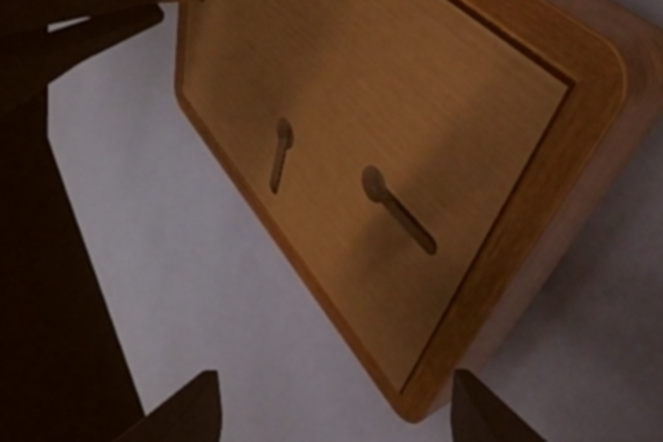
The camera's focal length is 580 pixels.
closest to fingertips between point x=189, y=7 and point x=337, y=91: point x=337, y=91
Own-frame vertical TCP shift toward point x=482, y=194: up
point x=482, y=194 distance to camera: 0.12m
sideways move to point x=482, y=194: right by 0.03m
